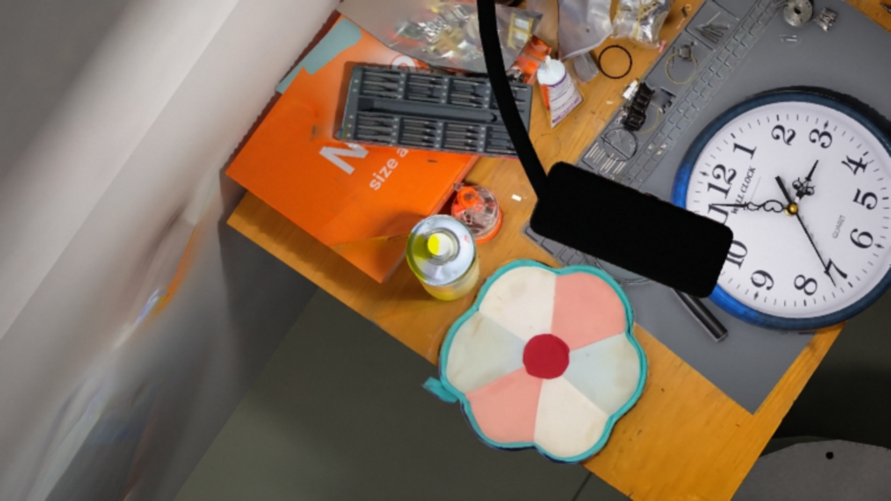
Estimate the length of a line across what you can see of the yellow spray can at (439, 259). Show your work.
Real span ≈ 6.4 cm
Edges: (414, 272), (475, 242)
Span in pixels = sqrt((475 - 414)^2 + (272 - 242)^2) = 68 px
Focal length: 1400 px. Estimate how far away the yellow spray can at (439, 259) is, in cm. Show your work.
Depth = focal length * real span / span in pixels = 1400 * 6.4 / 68 = 131.8 cm
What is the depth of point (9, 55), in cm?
85.9
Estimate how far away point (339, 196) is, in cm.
141.5
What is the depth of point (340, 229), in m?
1.412
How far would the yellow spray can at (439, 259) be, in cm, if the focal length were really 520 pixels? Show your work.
Depth = focal length * real span / span in pixels = 520 * 6.4 / 68 = 48.9 cm
